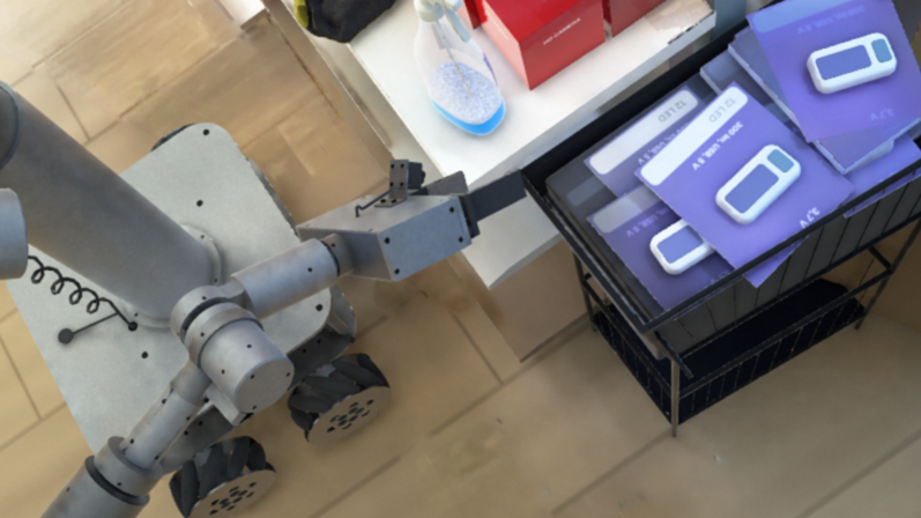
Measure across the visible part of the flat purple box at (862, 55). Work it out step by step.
Real span ≈ 14.8 cm
Endpoints: (782, 89), (907, 38)
Apparent span = √((907 - 782)² + (89 - 38)²) = 135 px
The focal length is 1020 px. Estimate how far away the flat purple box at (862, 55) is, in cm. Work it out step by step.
Depth = focal length × real span / apparent span = 1020 × 14.8 / 135 = 111.8 cm
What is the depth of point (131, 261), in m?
1.547
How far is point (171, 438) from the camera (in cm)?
79.3
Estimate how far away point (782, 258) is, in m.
1.117
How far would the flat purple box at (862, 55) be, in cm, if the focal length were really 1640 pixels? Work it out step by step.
Depth = focal length × real span / apparent span = 1640 × 14.8 / 135 = 179.8 cm
